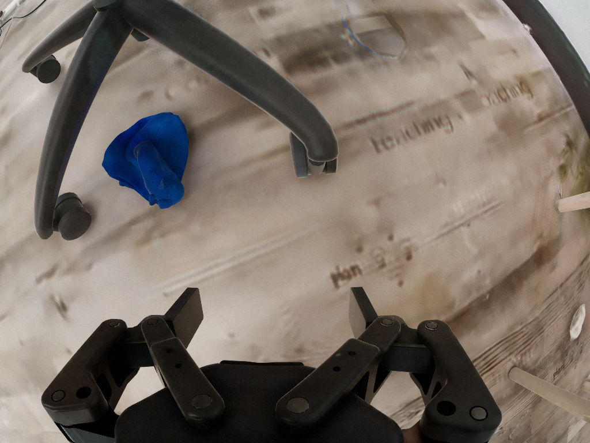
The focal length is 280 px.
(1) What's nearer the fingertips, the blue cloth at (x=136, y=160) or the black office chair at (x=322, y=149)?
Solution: I'd say the black office chair.
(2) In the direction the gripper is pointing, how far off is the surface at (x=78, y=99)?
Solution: It's 113 mm.
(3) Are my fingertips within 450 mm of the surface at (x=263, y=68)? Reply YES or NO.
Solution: YES.
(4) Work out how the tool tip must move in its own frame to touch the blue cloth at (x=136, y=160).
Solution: Move 198 mm left, 90 mm up and 175 mm forward.
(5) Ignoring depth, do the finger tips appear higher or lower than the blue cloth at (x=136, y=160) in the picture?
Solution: In the picture, the finger tips appear lower than the blue cloth at (x=136, y=160).
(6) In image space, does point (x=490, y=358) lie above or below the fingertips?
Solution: Point (x=490, y=358) appears below the fingertips in the image.
